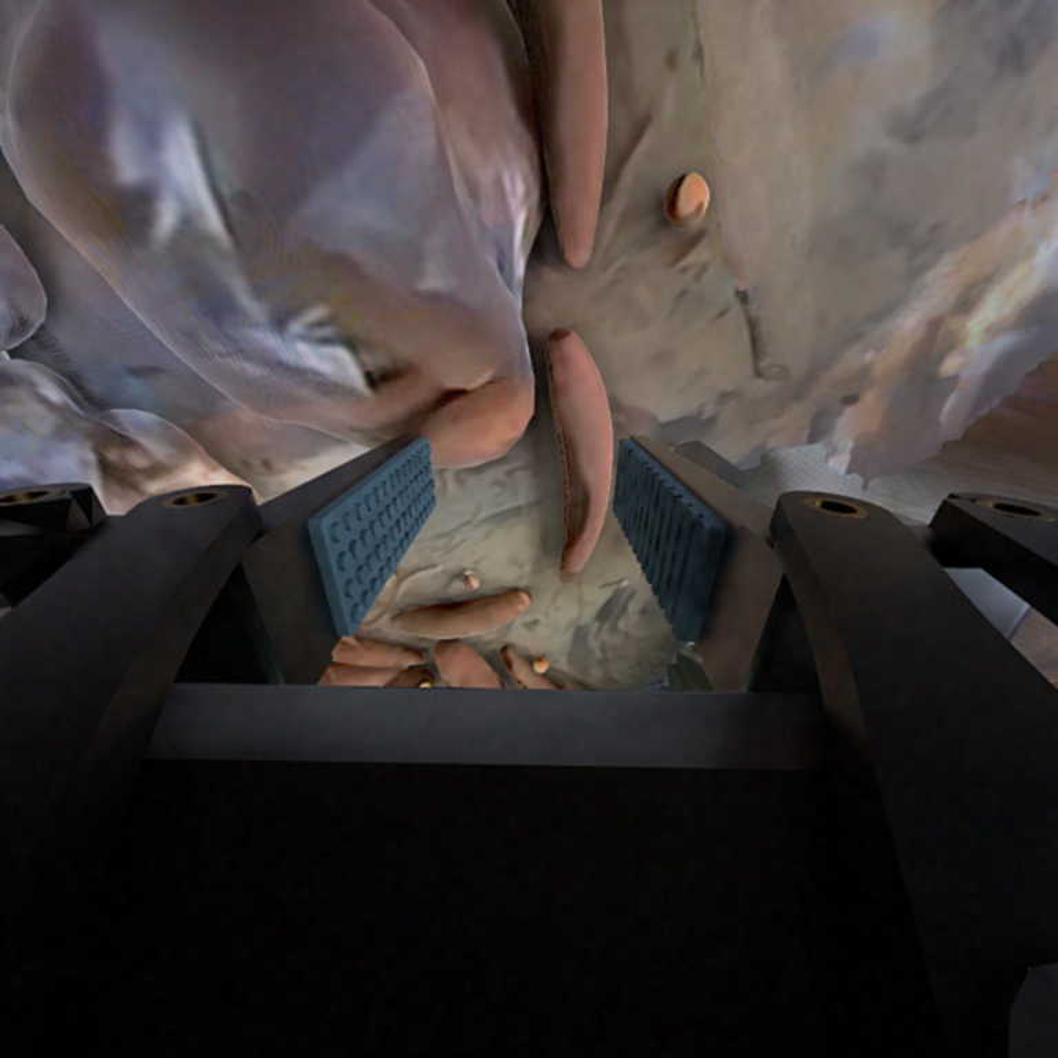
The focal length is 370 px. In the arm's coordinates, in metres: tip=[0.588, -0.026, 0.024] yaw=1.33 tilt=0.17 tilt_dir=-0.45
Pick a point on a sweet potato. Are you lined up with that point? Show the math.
Sweet potato: at (568, 124)
Spot straight below the gripper: (536, 386)
Offset right in the picture ≈ 0.010 m
Offset up in the picture ≈ 0.090 m
Picture right, in the arm's axes = (cos(yaw), sin(yaw)) = (cos(1.33), sin(1.33)) = (0.238, 0.971)
Picture up, in the arm's axes = (-sin(yaw), cos(yaw)) = (-0.971, 0.238)
Move = offset right × picture right + offset up × picture up = 0.010 × (0.238, 0.971) + 0.090 × (-0.971, 0.238) = (-0.085, 0.031) m
Goal = tip + move = (0.588, -0.026) + (-0.085, 0.031) = (0.503, 0.005) m
Distance to move = √((-0.085)² + 0.031²) = 0.090 m
Lined up (within 0.02 m)? 0.090 ≥ 0.02, so no
